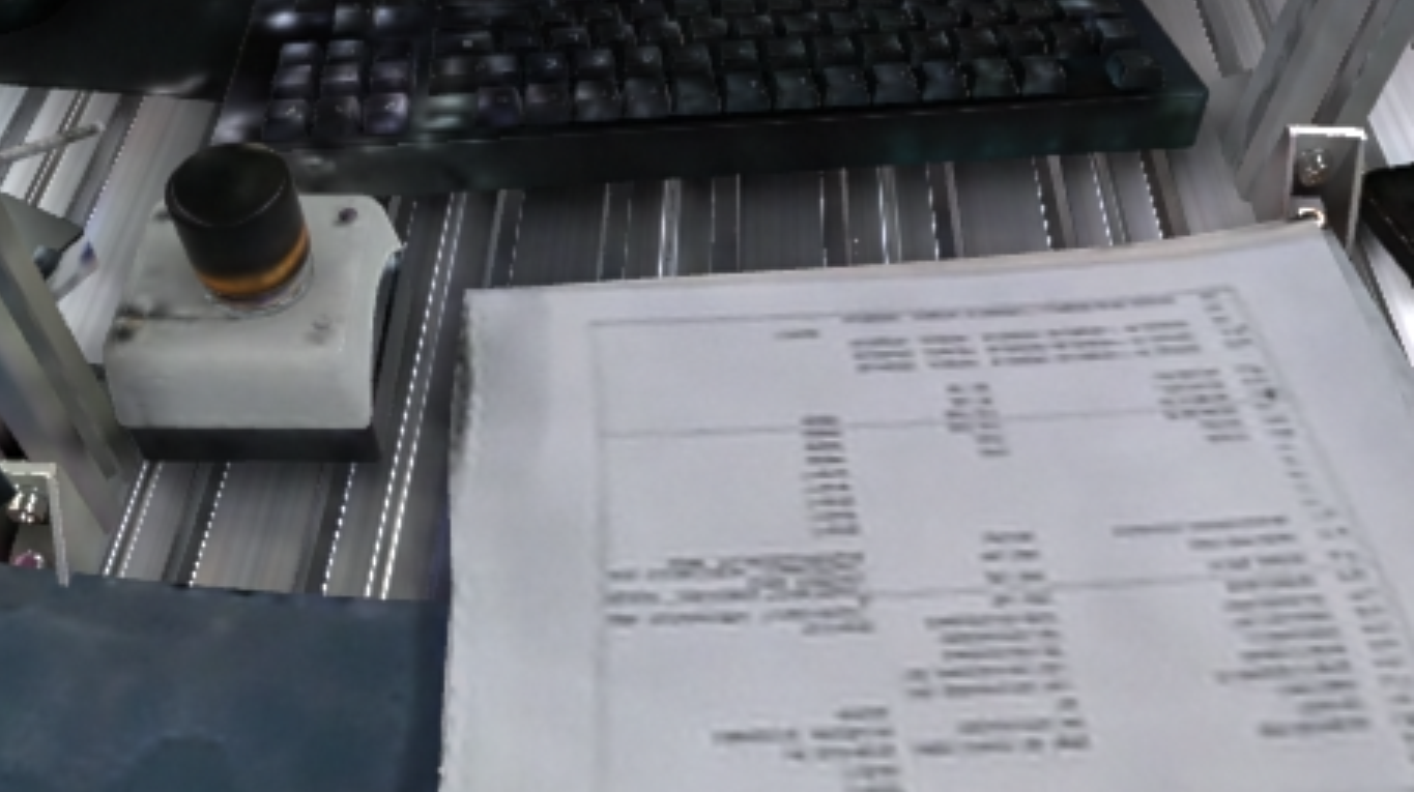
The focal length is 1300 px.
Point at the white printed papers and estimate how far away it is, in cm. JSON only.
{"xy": [1101, 489], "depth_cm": 38.8}
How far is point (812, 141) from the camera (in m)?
0.474
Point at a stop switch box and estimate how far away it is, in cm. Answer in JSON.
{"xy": [262, 346], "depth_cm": 37.3}
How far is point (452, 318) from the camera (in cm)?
44.6
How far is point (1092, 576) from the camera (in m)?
0.369
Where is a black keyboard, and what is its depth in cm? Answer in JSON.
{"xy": [1014, 69], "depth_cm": 47.9}
